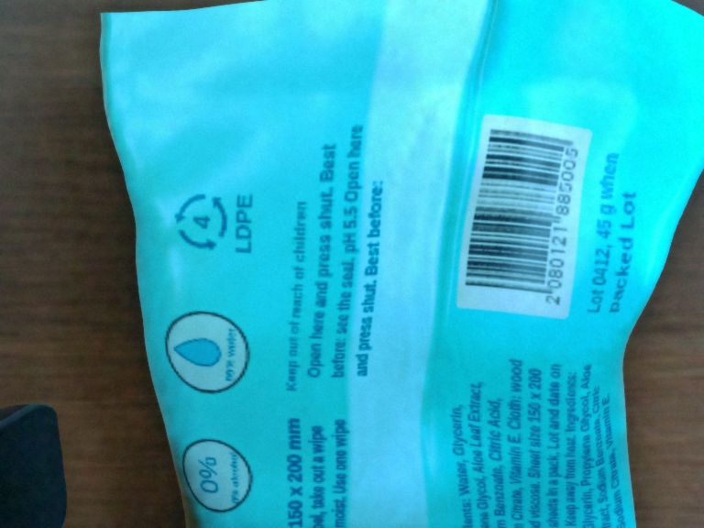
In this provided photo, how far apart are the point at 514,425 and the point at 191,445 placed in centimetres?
4.5

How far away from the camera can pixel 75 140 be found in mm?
125

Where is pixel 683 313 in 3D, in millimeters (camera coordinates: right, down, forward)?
(53, 8, 135)

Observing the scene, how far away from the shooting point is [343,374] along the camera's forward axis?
0.365ft

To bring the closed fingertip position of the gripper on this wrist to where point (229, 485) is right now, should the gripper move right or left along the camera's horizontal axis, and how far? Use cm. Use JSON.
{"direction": "left", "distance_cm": 2.7}

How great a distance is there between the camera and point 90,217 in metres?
0.129

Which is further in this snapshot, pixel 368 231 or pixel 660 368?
pixel 660 368

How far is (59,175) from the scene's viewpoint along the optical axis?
0.127m

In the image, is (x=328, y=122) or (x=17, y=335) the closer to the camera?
(x=328, y=122)

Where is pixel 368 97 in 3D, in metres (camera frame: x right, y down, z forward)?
(0.002, -0.020, 0.101)

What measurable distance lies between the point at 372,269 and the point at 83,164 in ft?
0.164

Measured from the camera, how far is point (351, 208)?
0.104 m

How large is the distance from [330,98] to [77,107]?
44 mm

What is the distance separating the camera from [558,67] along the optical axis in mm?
104

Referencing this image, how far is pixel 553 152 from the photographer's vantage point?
106mm

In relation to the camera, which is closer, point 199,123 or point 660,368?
point 199,123

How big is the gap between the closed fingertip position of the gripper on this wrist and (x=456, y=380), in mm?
19

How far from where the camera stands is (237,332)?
0.109 m

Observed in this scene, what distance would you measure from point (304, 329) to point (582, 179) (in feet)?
0.132

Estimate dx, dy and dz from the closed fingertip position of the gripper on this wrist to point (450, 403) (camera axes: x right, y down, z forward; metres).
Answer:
(0.004, -0.006, 0.018)

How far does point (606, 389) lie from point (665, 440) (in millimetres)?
37

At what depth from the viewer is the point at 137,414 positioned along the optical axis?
0.458 ft

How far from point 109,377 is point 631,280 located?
8.3 centimetres

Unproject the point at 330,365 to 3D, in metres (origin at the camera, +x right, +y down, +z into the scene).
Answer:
(-0.003, 0.013, 0.110)
